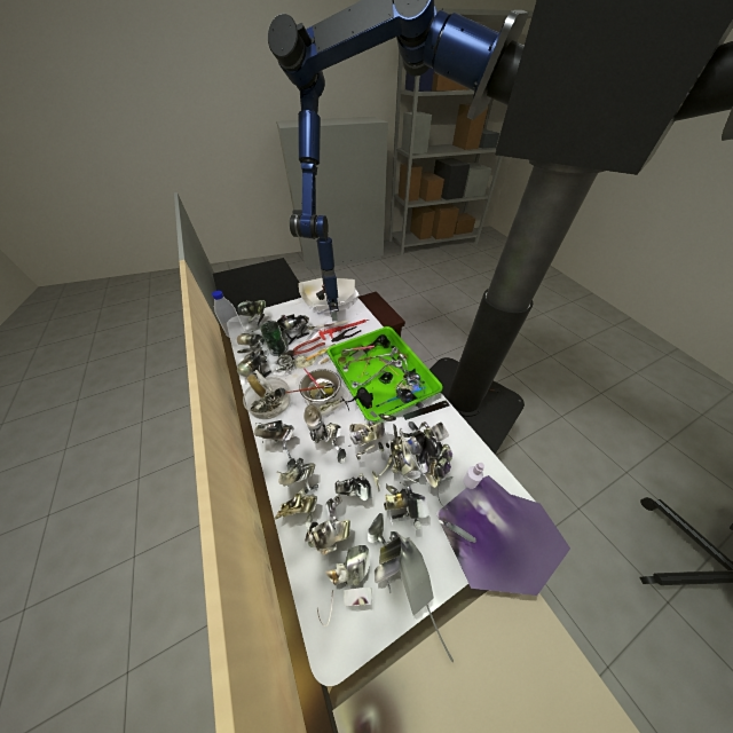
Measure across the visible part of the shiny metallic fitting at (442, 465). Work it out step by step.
Physical size ~ 10.5 cm
Opposite edges: (435, 486), (449, 446)
Size in the image = sqrt((449 - 435)**2 + (486 - 446)**2) = 42 px
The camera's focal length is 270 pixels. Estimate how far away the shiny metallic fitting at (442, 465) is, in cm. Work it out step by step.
Distance from the camera = focal length * physical size / size in the image = 270 * 10.5 / 42 = 67.5 cm
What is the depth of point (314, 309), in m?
1.278
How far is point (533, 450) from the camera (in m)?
1.572
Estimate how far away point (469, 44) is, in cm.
58.7
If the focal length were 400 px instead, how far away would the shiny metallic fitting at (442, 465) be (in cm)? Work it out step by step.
Distance from the camera = focal length * physical size / size in the image = 400 * 10.5 / 42 = 100.0 cm
